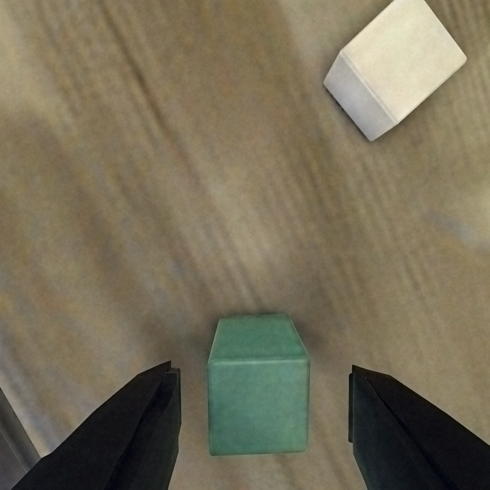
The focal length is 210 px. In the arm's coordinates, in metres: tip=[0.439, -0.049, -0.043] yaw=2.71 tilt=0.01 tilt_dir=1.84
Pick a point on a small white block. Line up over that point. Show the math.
Small white block: at (360, 80)
Going straight down, the gripper lands at: (258, 350)
Error right in the picture ≈ 0.031 m
Error up in the picture ≈ 0.099 m
Picture right, in the arm's axes = (cos(yaw), sin(yaw)) = (cos(2.71), sin(2.71)) = (-0.908, 0.418)
Picture up, in the arm's axes = (-sin(yaw), cos(yaw)) = (-0.418, -0.908)
Move = error right · picture right + error up · picture up = 0.031 · (-0.908, 0.418) + 0.099 · (-0.418, -0.908) = (-0.070, -0.077) m
Goal = tip + move = (0.439, -0.049) + (-0.070, -0.077) = (0.369, -0.126) m
Distance to move = √((-0.070)² + (-0.077)²) = 0.104 m
Already lined up (within 0.02 m)? 0.104 ≥ 0.02, so no
